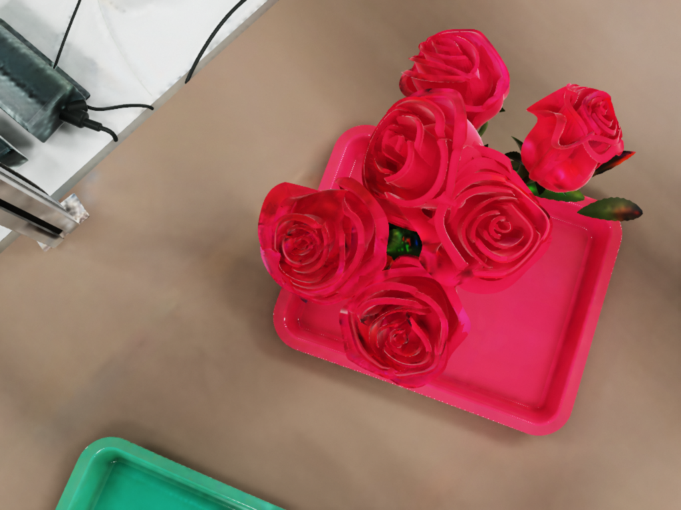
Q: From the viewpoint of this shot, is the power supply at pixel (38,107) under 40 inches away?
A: yep
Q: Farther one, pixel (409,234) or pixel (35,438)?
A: Pixel (35,438) is farther.
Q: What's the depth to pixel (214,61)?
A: Estimated at 32.6 inches.
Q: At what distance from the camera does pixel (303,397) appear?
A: 29.9 inches or so.
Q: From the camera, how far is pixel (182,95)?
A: Looks like 32.3 inches.
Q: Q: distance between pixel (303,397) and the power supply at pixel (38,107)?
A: Straight line: 17.3 inches.
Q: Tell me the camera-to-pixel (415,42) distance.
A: The depth is 32.6 inches.
